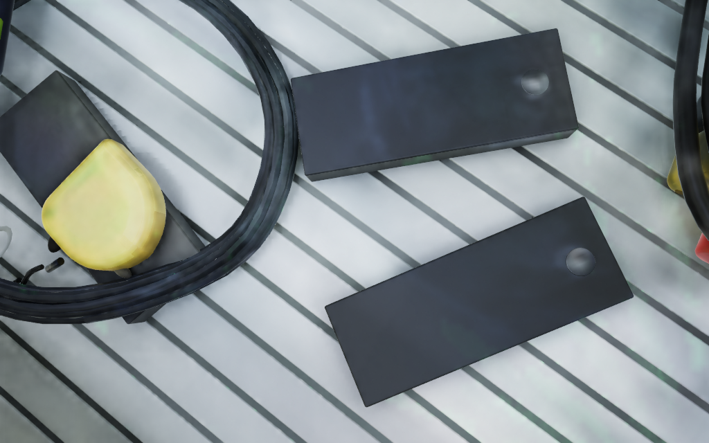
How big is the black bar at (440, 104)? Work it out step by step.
True span ≈ 15.1 cm
Edge pixels: (298, 131), (569, 81)
Span in pixels = sqrt((569 - 298)^2 + (131 - 81)^2) = 276 px
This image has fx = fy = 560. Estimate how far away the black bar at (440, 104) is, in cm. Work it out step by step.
Distance from the camera = focal length * true span / span in pixels = 560 * 15.1 / 276 = 30.6 cm
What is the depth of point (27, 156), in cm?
33.3
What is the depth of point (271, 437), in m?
0.321
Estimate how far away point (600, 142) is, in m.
0.322
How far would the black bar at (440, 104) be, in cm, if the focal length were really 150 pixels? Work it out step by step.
Distance from the camera = focal length * true span / span in pixels = 150 * 15.1 / 276 = 8.2 cm
